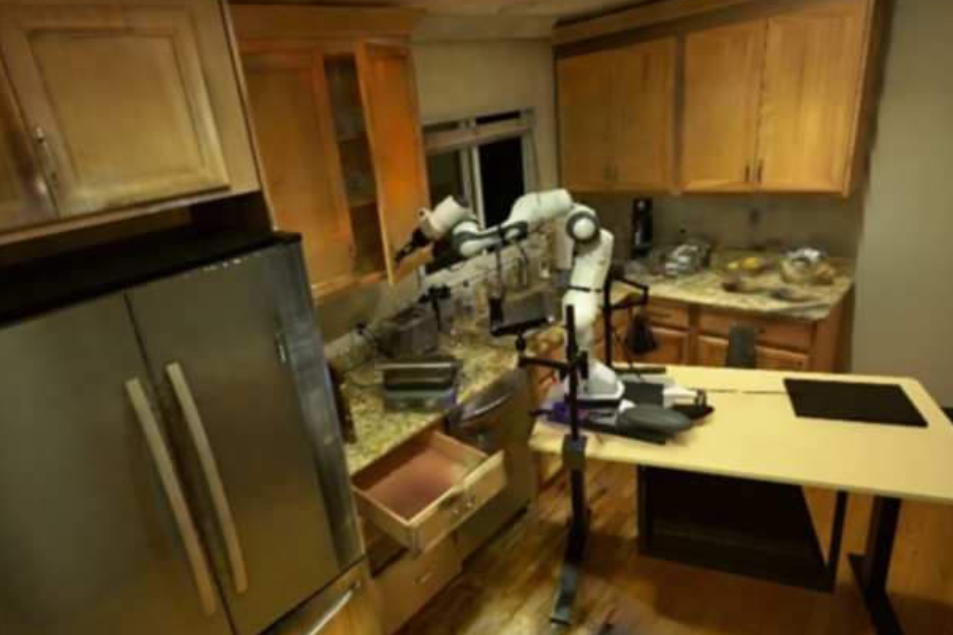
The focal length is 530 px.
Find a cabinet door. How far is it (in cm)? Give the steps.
Position in the image: (395, 155)
Opposite edges: (381, 44), (414, 271)
Apparent size = √((414 - 381)² + (271 - 44)²) = 229 px
Actual size ≈ 85.4 cm
Distance from the camera = focal length × actual size / apparent size = 530 × 85.4 / 229 = 197.7 cm
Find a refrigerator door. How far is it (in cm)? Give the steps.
Position in the image: (253, 496)
Opposite edges: (180, 467), (338, 416)
Apparent size = √((338 - 180)² + (467 - 416)²) = 166 px
Actual size ≈ 44.9 cm
Distance from the camera = focal length × actual size / apparent size = 530 × 44.9 / 166 = 143.4 cm
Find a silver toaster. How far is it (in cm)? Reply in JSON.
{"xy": [414, 329], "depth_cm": 250.5}
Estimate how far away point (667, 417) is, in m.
1.738
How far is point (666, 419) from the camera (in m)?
1.733
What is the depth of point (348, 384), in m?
2.417
